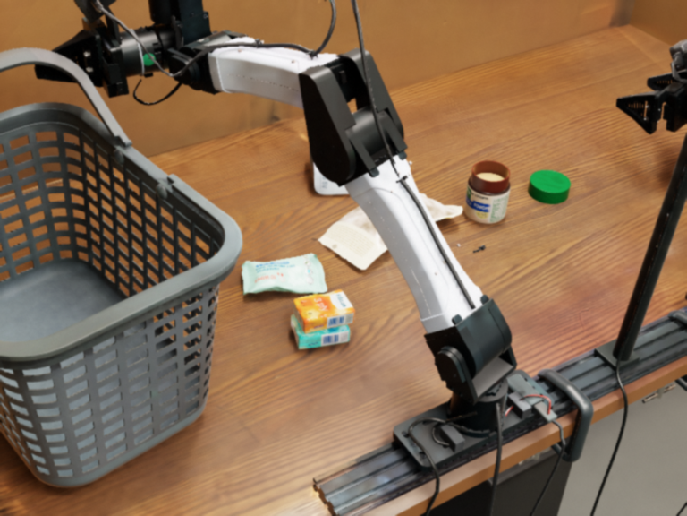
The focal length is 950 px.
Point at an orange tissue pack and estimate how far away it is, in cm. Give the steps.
Position in the image: (319, 307)
Opposite edges: (296, 317), (351, 304)
Apparent size = sqrt((351 - 296)^2 + (317 - 304)^2) = 57 px
True size ≈ 7.6 cm
Distance = focal length * true size / apparent size = 950 * 7.6 / 57 = 126.7 cm
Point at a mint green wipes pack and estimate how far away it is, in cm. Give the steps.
Position in the image: (291, 270)
Opposite edges: (243, 278), (323, 273)
Apparent size = sqrt((323 - 243)^2 + (278 - 273)^2) = 80 px
True size ≈ 11.6 cm
Distance = focal length * true size / apparent size = 950 * 11.6 / 80 = 137.8 cm
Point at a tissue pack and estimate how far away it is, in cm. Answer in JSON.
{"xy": [303, 339], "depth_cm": 126.1}
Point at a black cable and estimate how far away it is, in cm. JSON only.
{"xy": [596, 503], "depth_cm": 134.8}
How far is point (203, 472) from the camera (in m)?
1.113
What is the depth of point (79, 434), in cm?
111.6
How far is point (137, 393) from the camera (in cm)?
102.5
